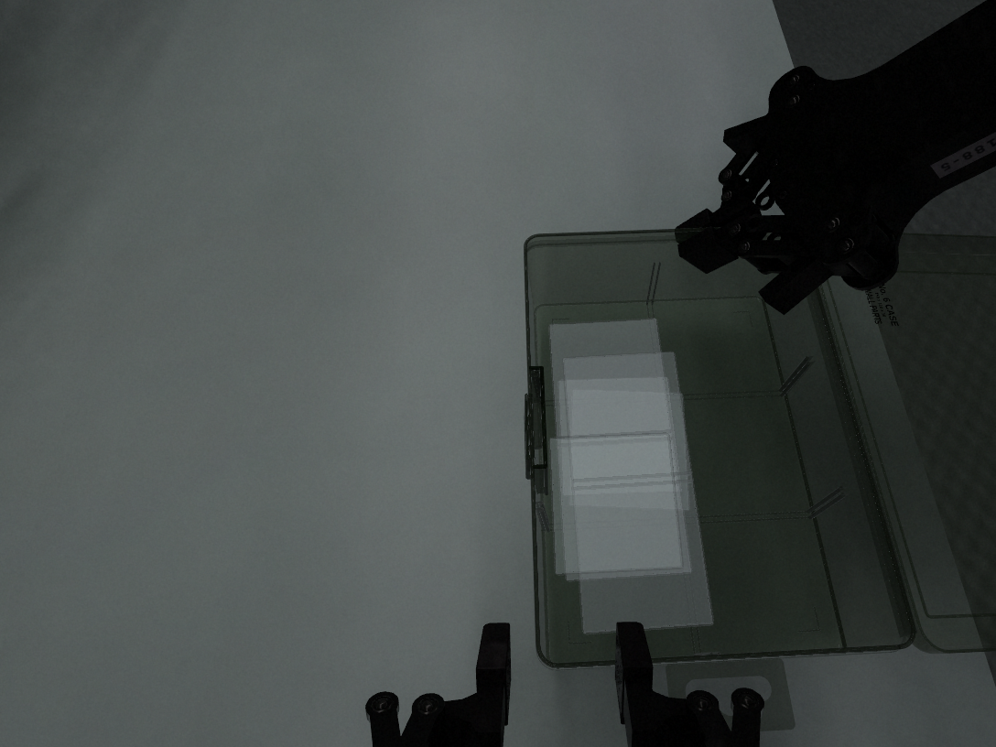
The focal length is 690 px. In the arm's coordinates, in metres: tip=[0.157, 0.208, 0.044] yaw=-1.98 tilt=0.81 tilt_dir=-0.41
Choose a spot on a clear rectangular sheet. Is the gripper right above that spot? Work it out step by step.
Clear rectangular sheet: pixel (621, 408)
Where the gripper would land: (560, 669)
Offset right in the image: about 0.026 m
Offset up in the image: about 0.096 m
Image right, in the arm's axes = (cos(yaw), sin(yaw)) = (cos(-1.98), sin(-1.98)) = (-0.398, -0.917)
Image up, in the arm's axes = (-sin(yaw), cos(yaw)) = (0.917, -0.398)
Move = offset right * image right + offset up * image up = 0.026 * (-0.398, -0.917) + 0.096 * (0.917, -0.398) = (0.078, -0.062) m
Goal = tip + move = (0.157, 0.208) + (0.078, -0.062) = (0.235, 0.146) m
Distance to move = sqrt(0.078^2 + (-0.062)^2) = 0.100 m
Lined up (within 0.02 m)? 0.100 >= 0.02, so no
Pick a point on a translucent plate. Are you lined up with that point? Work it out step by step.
Translucent plate: pixel (640, 531)
Where the gripper would land: (560, 669)
Offset right in the image: about 0.031 m
Offset up in the image: about 0.047 m
Image right, in the arm's axes = (cos(yaw), sin(yaw)) = (cos(-1.98), sin(-1.98)) = (-0.398, -0.917)
Image up, in the arm's axes = (-sin(yaw), cos(yaw)) = (0.917, -0.398)
Move = offset right * image right + offset up * image up = 0.031 * (-0.398, -0.917) + 0.047 * (0.917, -0.398) = (0.031, -0.047) m
Goal = tip + move = (0.157, 0.208) + (0.031, -0.047) = (0.188, 0.161) m
Distance to move = sqrt(0.031^2 + (-0.047)^2) = 0.056 m
Lined up (within 0.02 m)? 0.056 >= 0.02, so no
